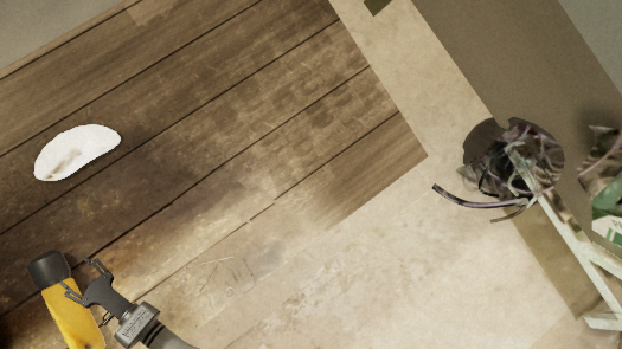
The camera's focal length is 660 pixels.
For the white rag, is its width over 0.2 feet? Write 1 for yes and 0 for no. 1
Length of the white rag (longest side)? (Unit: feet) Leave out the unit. 0.7
